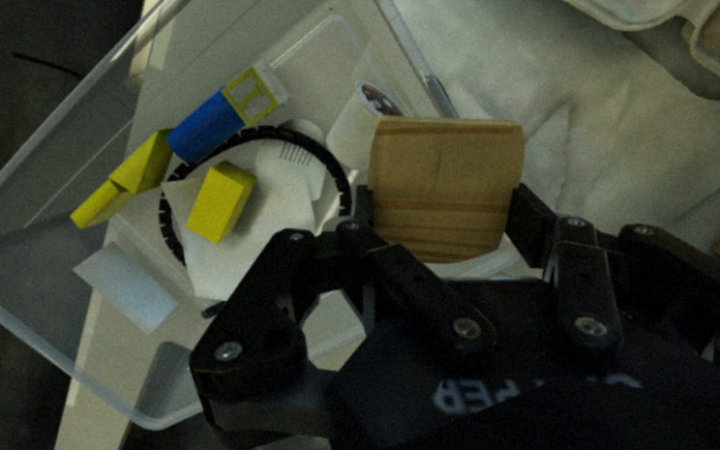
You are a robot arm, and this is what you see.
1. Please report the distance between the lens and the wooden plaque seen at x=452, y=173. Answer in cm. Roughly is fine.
15 cm
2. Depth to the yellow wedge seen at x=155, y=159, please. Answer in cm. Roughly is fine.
28 cm
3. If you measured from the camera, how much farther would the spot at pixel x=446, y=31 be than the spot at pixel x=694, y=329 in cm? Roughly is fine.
15 cm
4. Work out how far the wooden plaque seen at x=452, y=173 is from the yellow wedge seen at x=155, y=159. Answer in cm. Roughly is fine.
24 cm
